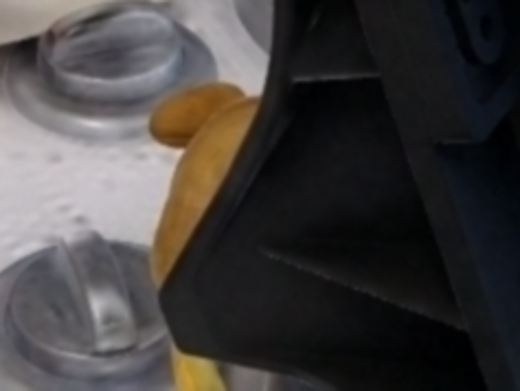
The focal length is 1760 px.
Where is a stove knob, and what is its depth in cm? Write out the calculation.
Position in the image: (93, 45)
Opposite edges: (37, 50), (181, 50)
Size in pixels = 181 − 37 = 144 px
Physical size ≈ 3.6 cm
Distance = focal length × physical size / size in pixels = 1760 × 3.6 / 144 = 44.0 cm
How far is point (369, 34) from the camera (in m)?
0.216
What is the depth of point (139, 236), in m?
0.398
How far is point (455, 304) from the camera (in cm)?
23.5
